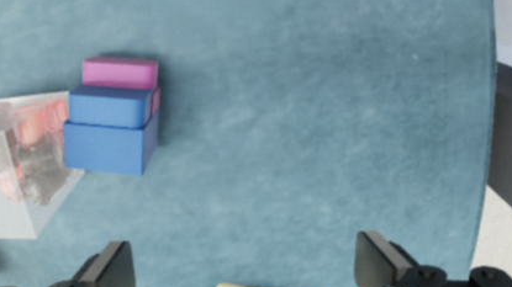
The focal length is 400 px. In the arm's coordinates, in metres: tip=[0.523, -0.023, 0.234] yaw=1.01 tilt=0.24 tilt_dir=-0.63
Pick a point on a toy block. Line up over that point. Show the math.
Toy block: pixel (116, 127)
Spot straight below the gripper: (239, 109)
Error right in the picture ≈ -0.089 m
Error up in the picture ≈ 0.009 m, ignoring height (the point only appears below the landing spot because of the viewpoint)
Picture right, in the arm's axes = (cos(yaw), sin(yaw)) = (cos(1.01), sin(1.01)) = (0.532, 0.847)
Picture up, in the arm's axes = (-sin(yaw), cos(yaw)) = (-0.847, 0.532)
Move = error right × picture right + error up × picture up = -0.089 × (0.532, 0.847) + 0.009 × (-0.847, 0.532) = (-0.055, -0.071) m
Goal = tip + move = (0.523, -0.023) + (-0.055, -0.071) = (0.468, -0.094) m
Length of the move = √((-0.055)² + (-0.071)²) = 0.090 m
Lined up to begin with (within 0.02 m)? 0.090 ≥ 0.02, so no
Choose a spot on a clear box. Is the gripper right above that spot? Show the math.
Clear box: pixel (24, 173)
Spot straight below the gripper: (239, 109)
Error right in the picture ≈ -0.151 m
Error up in the picture ≈ -0.008 m
Picture right, in the arm's axes = (cos(yaw), sin(yaw)) = (cos(1.01), sin(1.01)) = (0.532, 0.847)
Picture up, in the arm's axes = (-sin(yaw), cos(yaw)) = (-0.847, 0.532)
Move = error right × picture right + error up × picture up = -0.151 × (0.532, 0.847) + (-0.008) × (-0.847, 0.532) = (-0.074, -0.132) m
Goal = tip + move = (0.523, -0.023) + (-0.074, -0.132) = (0.449, -0.155) m
Length of the move = √((-0.074)² + (-0.132)²) = 0.151 m
Lined up (within 0.02 m)? 0.151 ≥ 0.02, so no
